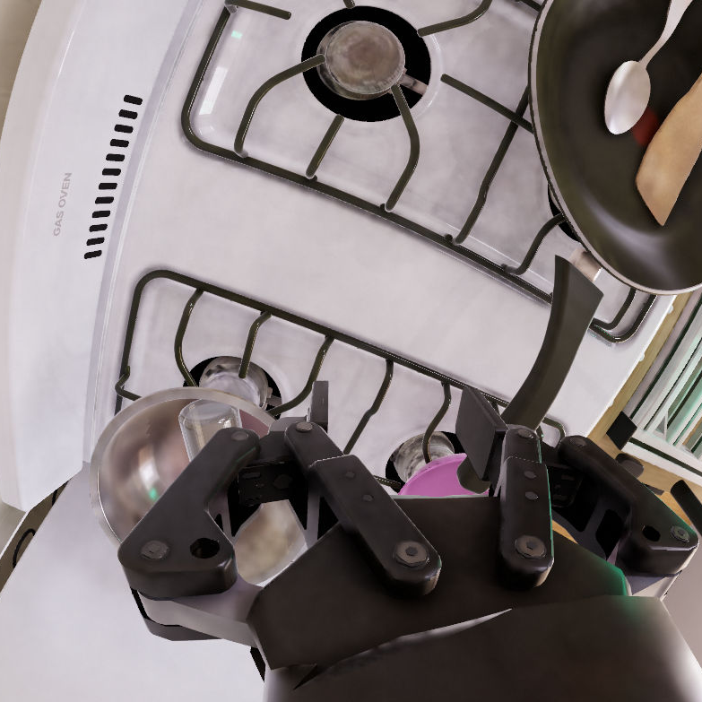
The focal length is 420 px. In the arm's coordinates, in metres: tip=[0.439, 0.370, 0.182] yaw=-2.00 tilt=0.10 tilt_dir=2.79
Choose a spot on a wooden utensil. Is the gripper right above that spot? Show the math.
Wooden utensil: pixel (661, 165)
Spot straight below the gripper: (361, 282)
Offset right in the picture ≈ 0.239 m
Offset up in the picture ≈ 0.141 m
Picture right, in the arm's axes = (cos(yaw), sin(yaw)) = (cos(-2.00), sin(-2.00)) = (-0.416, -0.909)
Picture up, in the arm's axes = (-sin(yaw), cos(yaw)) = (0.909, -0.416)
Move = offset right × picture right + offset up × picture up = 0.239 × (-0.416, -0.909) + 0.141 × (0.909, -0.416) = (0.029, -0.276) m
New position = tip + move = (0.439, 0.370) + (0.029, -0.276) = (0.468, 0.094) m
Distance to move = √(0.029² + (-0.276)²) = 0.278 m
Lined up (within 0.02 m)? 0.278 ≥ 0.02, so no
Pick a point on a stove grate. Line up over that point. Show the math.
Stove grate: pixel (389, 215)
Spot straight below the gripper: (361, 282)
Offset right in the picture ≈ 0.018 m
Offset up in the picture ≈ 0.055 m
Picture right, in the arm's axes = (cos(yaw), sin(yaw)) = (cos(-2.00), sin(-2.00)) = (-0.416, -0.909)
Picture up, in the arm's axes = (-sin(yaw), cos(yaw)) = (0.909, -0.416)
Move = offset right × picture right + offset up × picture up = 0.018 × (-0.416, -0.909) + 0.055 × (0.909, -0.416) = (0.043, -0.039) m
New position = tip + move = (0.439, 0.370) + (0.043, -0.039) = (0.482, 0.331) m
Distance to move = √(0.043² + (-0.039)²) = 0.058 m
Lined up already (within 0.02 m)? 0.058 ≥ 0.02, so no
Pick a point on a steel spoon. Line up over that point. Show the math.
Steel spoon: pixel (621, 93)
Spot straight below the gripper: (361, 282)
Offset right in the picture ≈ 0.191 m
Offset up in the picture ≈ 0.188 m
Picture right, in the arm's axes = (cos(yaw), sin(yaw)) = (cos(-2.00), sin(-2.00)) = (-0.416, -0.909)
Picture up, in the arm's axes = (-sin(yaw), cos(yaw)) = (0.909, -0.416)
Move = offset right × picture right + offset up × picture up = 0.191 × (-0.416, -0.909) + 0.188 × (0.909, -0.416) = (0.091, -0.252) m
New position = tip + move = (0.439, 0.370) + (0.091, -0.252) = (0.530, 0.118) m
Distance to move = √(0.091² + (-0.252)²) = 0.268 m
Lined up already (within 0.02 m)? 0.268 ≥ 0.02, so no
